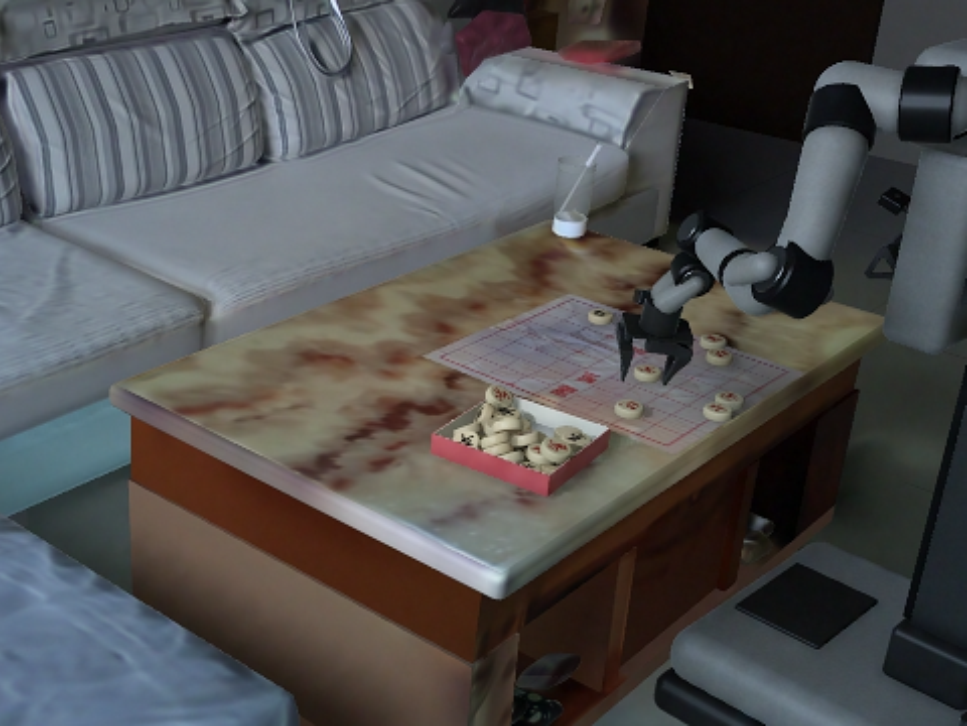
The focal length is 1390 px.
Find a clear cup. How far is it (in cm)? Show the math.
Pixel: (581, 194)
Edges: (570, 221), (578, 155)
Size in pixels = √((578 - 570)² + (221 - 155)²) = 66 px
Actual size ≈ 15.1 cm
Depth = focal length × actual size / size in pixels = 1390 × 15.1 / 66 = 318.0 cm
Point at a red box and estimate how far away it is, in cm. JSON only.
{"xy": [573, 466], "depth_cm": 206.1}
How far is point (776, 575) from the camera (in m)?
2.360
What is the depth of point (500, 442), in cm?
206.7
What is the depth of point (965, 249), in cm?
186.1
